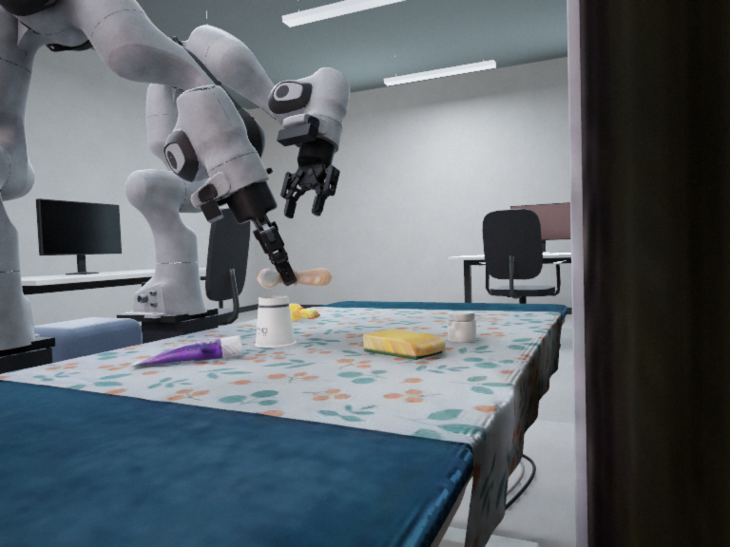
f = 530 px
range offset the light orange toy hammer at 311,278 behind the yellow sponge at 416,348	118 millimeters
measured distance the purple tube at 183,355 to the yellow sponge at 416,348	359 millimeters
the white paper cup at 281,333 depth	932 millimeters
